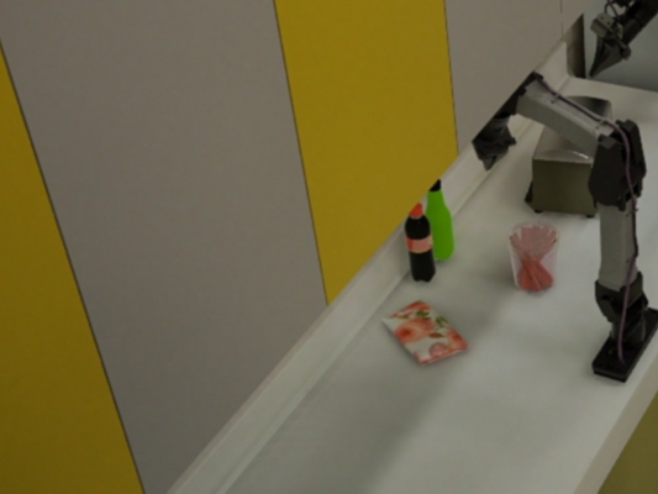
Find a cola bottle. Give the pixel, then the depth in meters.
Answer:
(424, 251), 2.758 meters

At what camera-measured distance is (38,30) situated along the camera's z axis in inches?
48.87

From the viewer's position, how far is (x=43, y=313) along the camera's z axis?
1340 millimetres

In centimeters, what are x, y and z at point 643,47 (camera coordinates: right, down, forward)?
(77.5, -49.1, 329.4)

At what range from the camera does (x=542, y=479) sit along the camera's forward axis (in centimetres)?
234.9

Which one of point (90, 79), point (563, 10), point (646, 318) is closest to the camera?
point (90, 79)

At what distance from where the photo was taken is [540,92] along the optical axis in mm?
2368

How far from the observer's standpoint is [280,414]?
2550 millimetres

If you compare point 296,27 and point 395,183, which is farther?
point 395,183

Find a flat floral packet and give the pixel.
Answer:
(422,334)

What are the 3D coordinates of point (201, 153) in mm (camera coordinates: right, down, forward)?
(-142, -104, 1504)

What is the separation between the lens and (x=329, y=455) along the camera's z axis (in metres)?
2.466

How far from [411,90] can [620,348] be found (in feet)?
2.632

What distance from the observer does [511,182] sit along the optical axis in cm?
306.3

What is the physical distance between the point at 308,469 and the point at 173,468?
864 mm

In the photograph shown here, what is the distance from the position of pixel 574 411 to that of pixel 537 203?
61.5 centimetres

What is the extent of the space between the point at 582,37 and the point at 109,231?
2.314 metres

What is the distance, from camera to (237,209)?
1591 millimetres

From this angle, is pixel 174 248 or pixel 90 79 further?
pixel 174 248
